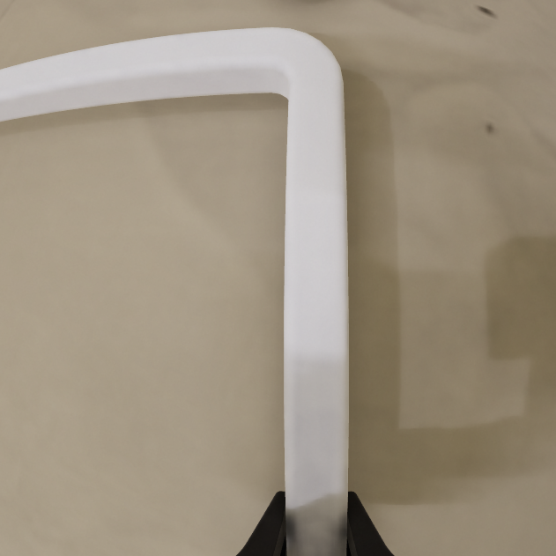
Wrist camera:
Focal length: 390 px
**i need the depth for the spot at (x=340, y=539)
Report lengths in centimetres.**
9.7

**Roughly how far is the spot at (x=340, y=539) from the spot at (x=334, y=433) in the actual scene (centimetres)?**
3.4

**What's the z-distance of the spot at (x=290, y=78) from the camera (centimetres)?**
11.3

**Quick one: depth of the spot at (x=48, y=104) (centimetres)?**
13.5

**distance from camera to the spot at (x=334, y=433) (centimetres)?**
10.0

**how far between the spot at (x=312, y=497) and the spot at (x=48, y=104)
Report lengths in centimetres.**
17.1

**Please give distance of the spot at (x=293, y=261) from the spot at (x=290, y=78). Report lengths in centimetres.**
5.8

